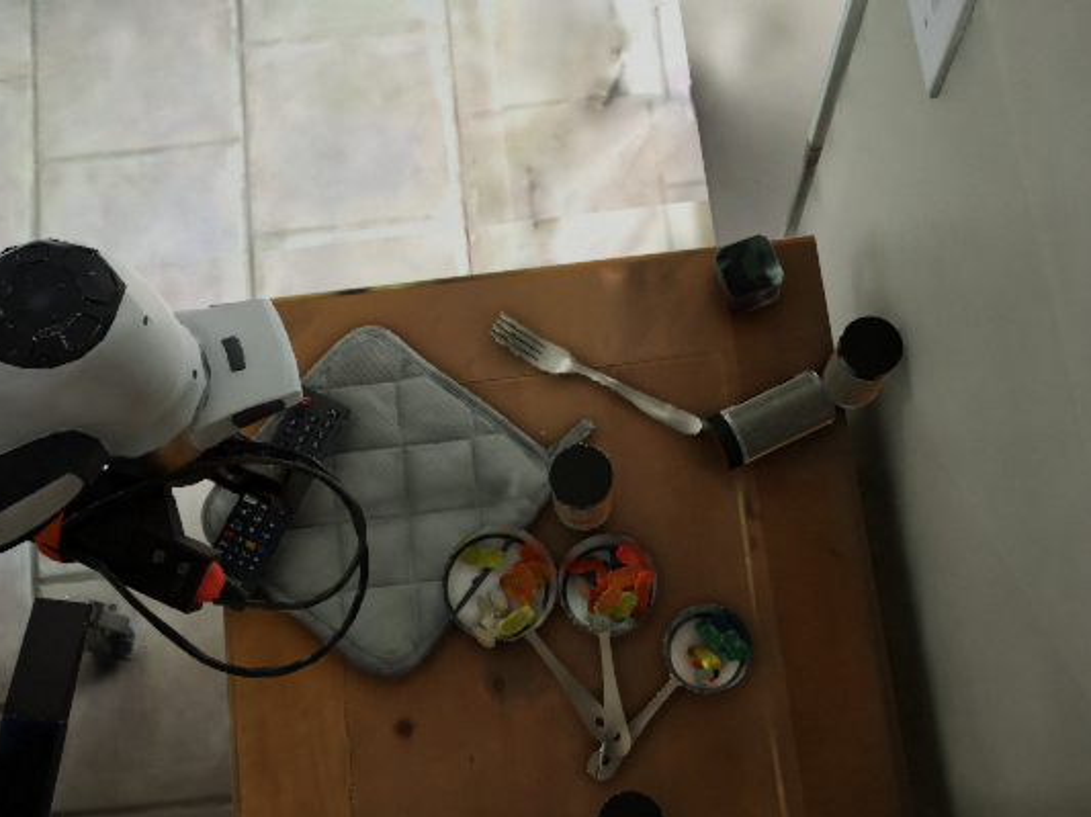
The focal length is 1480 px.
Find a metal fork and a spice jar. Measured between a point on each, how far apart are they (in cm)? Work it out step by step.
Metal fork: at (678, 418), depth ≈ 112.8 cm
Spice jar: at (770, 426), depth ≈ 108.3 cm
Gap across the image ≈ 6.4 cm
Depth gap = 112.8 − 108.3 = 4.5 cm
Straight-line distance = √(gap across the image² + depth gap²) = √(6.4² + 4.5²) = 7.8 cm
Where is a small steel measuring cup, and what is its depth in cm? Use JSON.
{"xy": [678, 631], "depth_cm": 108.4}
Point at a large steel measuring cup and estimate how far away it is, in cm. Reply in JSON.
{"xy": [455, 576], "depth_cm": 109.1}
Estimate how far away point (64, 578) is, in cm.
200.1
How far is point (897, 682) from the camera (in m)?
1.204
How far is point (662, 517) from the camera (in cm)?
111.0
